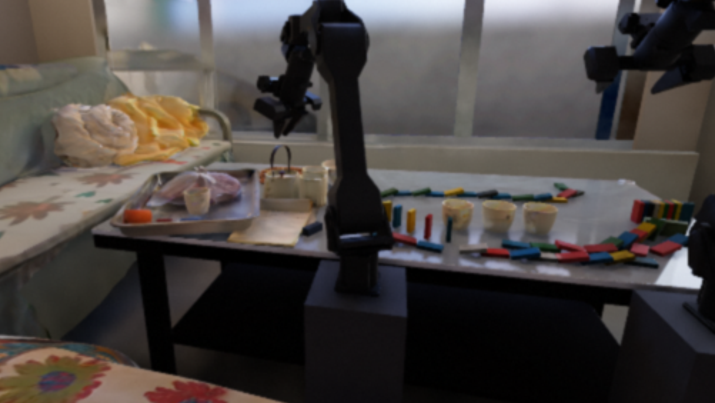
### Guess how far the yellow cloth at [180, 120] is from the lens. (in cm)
190.3

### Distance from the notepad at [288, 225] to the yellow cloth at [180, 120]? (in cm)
135.6

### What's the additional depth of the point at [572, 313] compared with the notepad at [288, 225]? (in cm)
36.5

